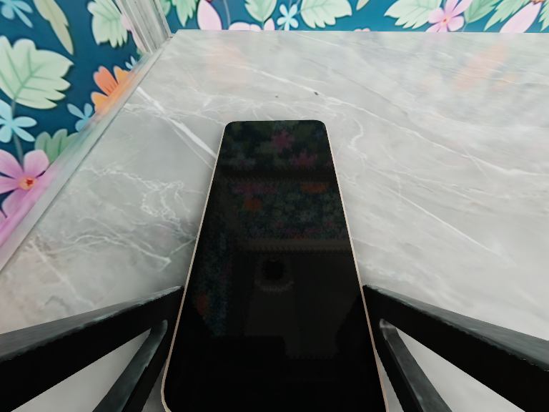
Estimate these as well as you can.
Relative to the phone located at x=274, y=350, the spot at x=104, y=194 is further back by 5.4cm.
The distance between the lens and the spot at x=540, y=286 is 9.2cm.
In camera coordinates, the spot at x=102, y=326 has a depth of 4.1cm.
